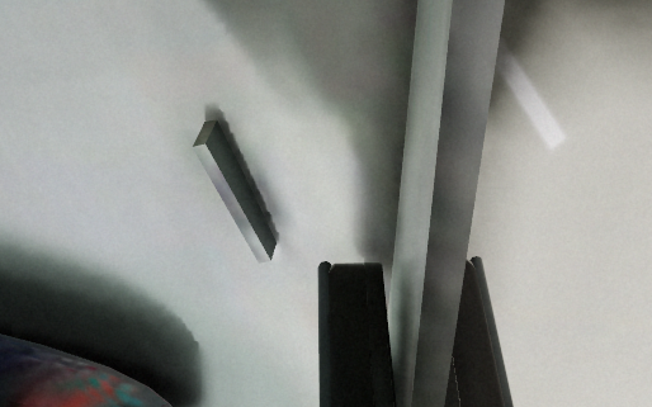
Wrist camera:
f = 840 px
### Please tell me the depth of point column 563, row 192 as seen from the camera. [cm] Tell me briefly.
Maybe 11.8 cm.

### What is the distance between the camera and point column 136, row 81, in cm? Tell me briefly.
The depth is 10.4 cm.

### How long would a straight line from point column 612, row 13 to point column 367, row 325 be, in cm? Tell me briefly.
Approximately 4.9 cm.

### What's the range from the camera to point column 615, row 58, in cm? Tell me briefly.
10.3 cm, roughly.

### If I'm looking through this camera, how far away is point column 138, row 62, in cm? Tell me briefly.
About 10.2 cm.

